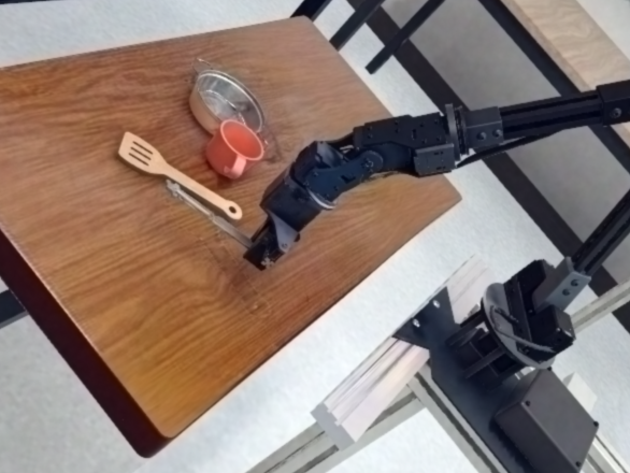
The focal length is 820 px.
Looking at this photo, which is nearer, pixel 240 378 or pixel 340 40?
pixel 240 378

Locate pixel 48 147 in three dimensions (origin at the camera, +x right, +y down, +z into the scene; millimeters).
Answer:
(-257, -86, 787)

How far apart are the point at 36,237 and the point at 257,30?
0.61 meters

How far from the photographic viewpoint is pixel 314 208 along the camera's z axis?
0.75 meters

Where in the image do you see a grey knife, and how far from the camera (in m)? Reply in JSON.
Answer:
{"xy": [203, 211], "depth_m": 0.786}

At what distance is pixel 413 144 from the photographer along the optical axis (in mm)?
687

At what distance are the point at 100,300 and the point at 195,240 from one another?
0.508 ft

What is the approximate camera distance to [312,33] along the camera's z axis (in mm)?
1339

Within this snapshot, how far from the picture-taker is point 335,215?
1.05m

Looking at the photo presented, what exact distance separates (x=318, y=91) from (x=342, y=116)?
0.167 ft

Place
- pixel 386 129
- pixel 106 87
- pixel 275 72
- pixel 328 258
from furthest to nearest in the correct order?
1. pixel 275 72
2. pixel 328 258
3. pixel 106 87
4. pixel 386 129

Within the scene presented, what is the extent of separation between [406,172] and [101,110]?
0.36 m

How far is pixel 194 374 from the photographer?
73.3cm

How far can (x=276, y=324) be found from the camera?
849 millimetres

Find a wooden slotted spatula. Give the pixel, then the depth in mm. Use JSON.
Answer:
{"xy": [141, 151], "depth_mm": 860}

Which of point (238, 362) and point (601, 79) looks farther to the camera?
point (601, 79)

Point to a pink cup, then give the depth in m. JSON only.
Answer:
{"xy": [234, 142], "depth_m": 0.967}

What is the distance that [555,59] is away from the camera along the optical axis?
2358mm

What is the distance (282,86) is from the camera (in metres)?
1.17

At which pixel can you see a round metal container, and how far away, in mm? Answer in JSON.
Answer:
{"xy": [215, 105], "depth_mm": 1020}

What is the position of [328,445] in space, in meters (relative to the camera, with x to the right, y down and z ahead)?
(0.016, 0.258, 1.008)
